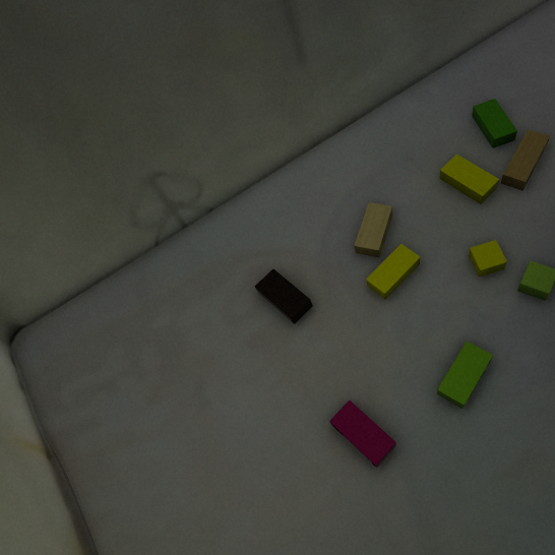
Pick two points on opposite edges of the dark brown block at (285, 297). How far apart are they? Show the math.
Real span ≈ 5.9 cm
Opposite edges: (263, 277), (304, 314)
Span in pixels = √((304 − 263)² + (314 − 277)²) = 55 px
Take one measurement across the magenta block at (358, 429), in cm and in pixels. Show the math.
Real span ≈ 5.7 cm
Opposite edges: (338, 411), (387, 455)
Span in pixels = √((387 − 338)² + (455 − 411)²) = 66 px
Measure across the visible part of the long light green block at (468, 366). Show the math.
Real span ≈ 5.7 cm
Opposite edges: (448, 401), (480, 347)
Span in pixels = √((480 − 448)² + (401 − 347)²) = 63 px
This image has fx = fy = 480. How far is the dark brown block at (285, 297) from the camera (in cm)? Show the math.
Depth = focal length × real span ÷ span in pixels = 480 × 5.9 ÷ 55 = 51.5 cm
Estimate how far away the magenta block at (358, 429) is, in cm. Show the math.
Depth = focal length × real span ÷ span in pixels = 480 × 5.7 ÷ 66 = 41.5 cm
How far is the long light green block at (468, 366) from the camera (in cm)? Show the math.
Depth = focal length × real span ÷ span in pixels = 480 × 5.7 ÷ 63 = 43.4 cm
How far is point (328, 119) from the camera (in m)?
0.57
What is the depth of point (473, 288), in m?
0.48
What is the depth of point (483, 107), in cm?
55.3
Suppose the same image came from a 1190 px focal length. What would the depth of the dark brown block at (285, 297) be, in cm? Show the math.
Depth = focal length × real span ÷ span in pixels = 1190 × 5.9 ÷ 55 = 127.7 cm
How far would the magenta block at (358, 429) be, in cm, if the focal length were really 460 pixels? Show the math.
Depth = focal length × real span ÷ span in pixels = 460 × 5.7 ÷ 66 = 39.7 cm
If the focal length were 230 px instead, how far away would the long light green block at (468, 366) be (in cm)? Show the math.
Depth = focal length × real span ÷ span in pixels = 230 × 5.7 ÷ 63 = 20.8 cm
